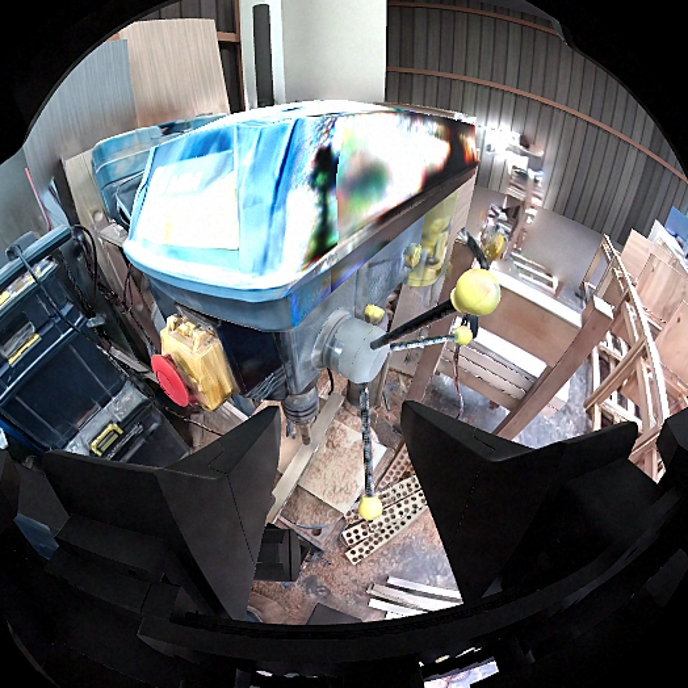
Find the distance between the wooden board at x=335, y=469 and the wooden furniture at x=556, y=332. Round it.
Looks like 0.49 metres.
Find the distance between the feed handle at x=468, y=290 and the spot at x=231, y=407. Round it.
Looks like 0.88 metres.
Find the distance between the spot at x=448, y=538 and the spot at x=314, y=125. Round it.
Looks like 0.16 metres.
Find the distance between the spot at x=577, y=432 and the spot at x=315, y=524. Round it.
Looks like 1.27 metres.
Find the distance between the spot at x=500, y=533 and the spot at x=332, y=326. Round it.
Looks like 0.24 metres.
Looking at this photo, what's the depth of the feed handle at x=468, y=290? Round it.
Maybe 0.14 metres.
